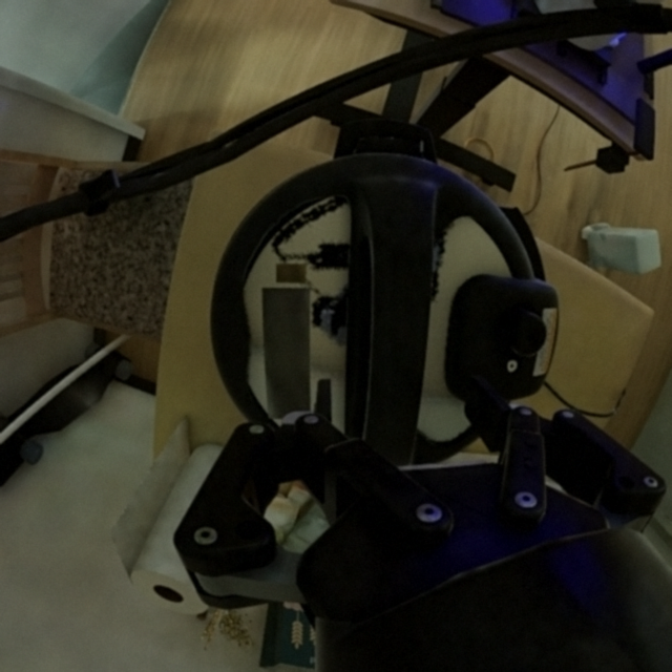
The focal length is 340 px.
Query: What forward advance puts the fingertips level with the surface at (349, 254) (cm)?
Result: 6.3 cm
Query: How far above or below the gripper's pointing line does the surface at (349, 254) sit in the in-hand camera (cm)?
Result: Up by 6.3 cm
Query: In the approach direction, what's the distance between the fingertips and the surface at (215, 251) (cm)?
Result: 33.4 cm
Query: To center the gripper on the surface at (349, 254), go left or right?
Result: Left
Query: From where the fingers are now, what move reaches the surface at (190, 500)? Give all three directions. Measure in cm.
Result: Left by 23.5 cm; down by 27.0 cm; forward by 18.3 cm
Query: Tell me how to nudge the arm so it's aiming right at the surface at (215, 251). Measure in cm.
Result: Left by 20.2 cm; up by 5.8 cm
